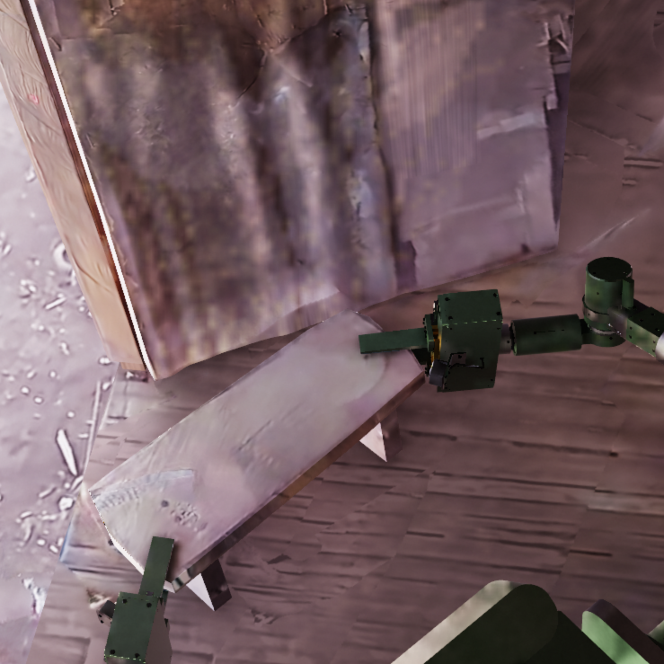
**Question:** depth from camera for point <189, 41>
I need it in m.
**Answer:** 1.72 metres

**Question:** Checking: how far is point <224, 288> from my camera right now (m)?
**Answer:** 2.05 metres

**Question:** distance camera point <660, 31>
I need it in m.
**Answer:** 2.46 metres

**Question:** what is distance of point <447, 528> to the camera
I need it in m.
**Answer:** 2.00 metres

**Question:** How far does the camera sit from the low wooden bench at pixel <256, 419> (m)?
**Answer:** 1.90 metres

